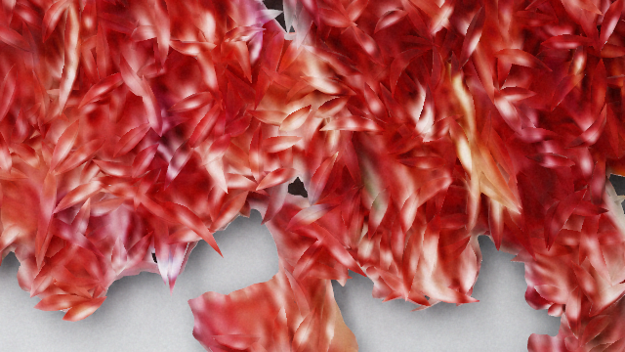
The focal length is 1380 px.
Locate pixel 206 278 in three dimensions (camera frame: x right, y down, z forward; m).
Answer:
(-0.031, 0.030, 0.404)

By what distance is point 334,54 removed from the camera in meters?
0.40

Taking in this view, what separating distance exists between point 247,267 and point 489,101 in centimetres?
8.7

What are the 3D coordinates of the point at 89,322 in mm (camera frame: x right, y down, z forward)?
(-65, 42, 399)

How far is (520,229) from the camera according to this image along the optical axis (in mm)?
394

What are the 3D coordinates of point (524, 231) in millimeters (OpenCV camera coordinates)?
(61, 16, 394)

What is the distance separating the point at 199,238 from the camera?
0.39 m

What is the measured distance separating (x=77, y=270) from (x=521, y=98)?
136 mm

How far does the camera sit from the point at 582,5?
0.40 m

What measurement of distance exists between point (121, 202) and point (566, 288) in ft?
0.42

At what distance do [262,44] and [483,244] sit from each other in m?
0.09

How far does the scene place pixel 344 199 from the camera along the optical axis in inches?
15.53

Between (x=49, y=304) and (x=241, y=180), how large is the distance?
0.212 feet

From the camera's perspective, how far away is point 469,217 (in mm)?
395

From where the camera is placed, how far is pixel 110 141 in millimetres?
397

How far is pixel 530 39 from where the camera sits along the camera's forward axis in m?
0.41

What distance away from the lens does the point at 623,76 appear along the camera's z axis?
402mm

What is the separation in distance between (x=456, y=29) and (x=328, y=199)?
0.07 meters
